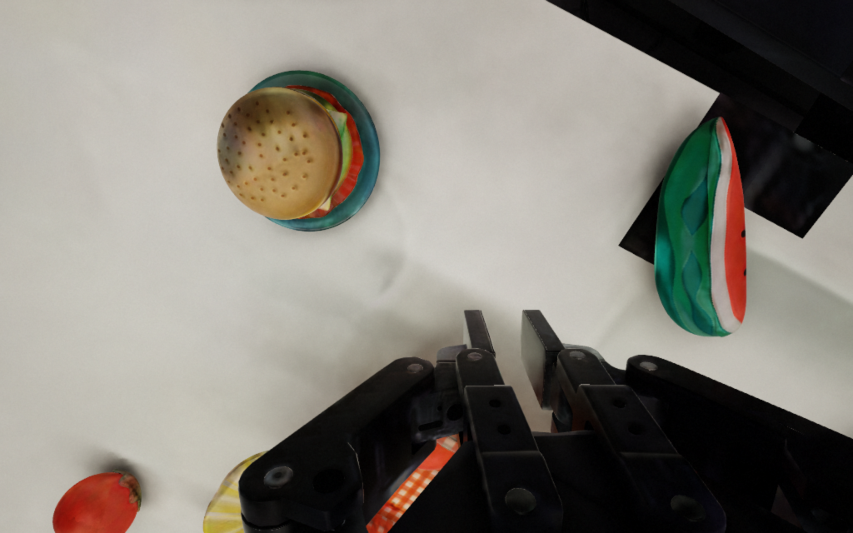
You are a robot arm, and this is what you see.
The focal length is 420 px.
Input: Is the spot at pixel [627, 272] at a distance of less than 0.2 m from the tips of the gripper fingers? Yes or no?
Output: Yes
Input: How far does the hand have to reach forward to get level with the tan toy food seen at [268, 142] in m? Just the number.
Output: 0.063
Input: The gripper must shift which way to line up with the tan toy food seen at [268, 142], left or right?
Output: left
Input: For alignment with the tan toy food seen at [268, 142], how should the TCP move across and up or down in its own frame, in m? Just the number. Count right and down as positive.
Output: -0.110, -0.074
